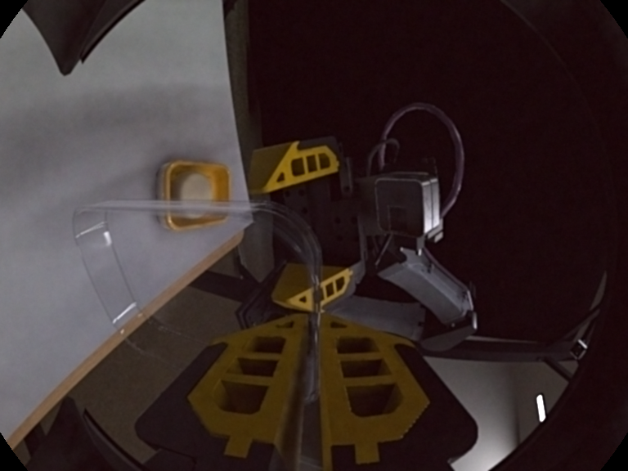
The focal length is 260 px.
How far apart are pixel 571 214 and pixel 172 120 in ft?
4.774

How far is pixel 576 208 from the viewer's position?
28.29 inches

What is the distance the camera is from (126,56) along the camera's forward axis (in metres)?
0.201

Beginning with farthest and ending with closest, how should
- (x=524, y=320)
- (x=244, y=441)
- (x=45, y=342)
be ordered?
(x=524, y=320)
(x=45, y=342)
(x=244, y=441)

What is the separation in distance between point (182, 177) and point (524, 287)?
56.20 inches

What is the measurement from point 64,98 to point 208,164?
0.756 feet

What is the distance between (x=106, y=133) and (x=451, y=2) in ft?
4.021

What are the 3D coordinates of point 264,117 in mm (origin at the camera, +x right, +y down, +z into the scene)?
(-284, -678, 1340)

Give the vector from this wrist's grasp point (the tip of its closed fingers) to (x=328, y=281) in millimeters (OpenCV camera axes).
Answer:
(11, 0, 93)

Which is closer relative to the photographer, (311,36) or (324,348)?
(324,348)

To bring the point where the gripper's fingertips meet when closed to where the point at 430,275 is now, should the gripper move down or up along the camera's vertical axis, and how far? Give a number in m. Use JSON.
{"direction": "down", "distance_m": 0.022}

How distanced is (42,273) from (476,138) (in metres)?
1.298

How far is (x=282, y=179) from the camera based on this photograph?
0.491 feet

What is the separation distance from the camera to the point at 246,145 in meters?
1.392

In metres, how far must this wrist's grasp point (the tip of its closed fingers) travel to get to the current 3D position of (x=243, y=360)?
0.040

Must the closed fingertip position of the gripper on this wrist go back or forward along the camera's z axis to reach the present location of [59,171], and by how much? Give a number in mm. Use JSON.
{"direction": "forward", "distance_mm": 71}

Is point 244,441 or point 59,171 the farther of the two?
point 59,171

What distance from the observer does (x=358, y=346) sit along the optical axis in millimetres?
71

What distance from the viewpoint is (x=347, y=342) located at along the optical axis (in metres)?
0.070

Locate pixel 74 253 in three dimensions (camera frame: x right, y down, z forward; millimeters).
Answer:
(-263, 19, 192)

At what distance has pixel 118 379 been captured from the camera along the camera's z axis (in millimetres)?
691

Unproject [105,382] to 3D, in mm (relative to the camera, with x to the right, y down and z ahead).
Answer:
(-799, 561, 627)

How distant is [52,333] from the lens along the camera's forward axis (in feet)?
0.518

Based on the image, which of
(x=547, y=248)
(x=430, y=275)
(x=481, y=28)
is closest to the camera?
(x=430, y=275)

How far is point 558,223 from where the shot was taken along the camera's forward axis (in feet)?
2.605

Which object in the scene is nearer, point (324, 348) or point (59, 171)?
point (324, 348)

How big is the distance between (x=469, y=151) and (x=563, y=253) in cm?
70.7
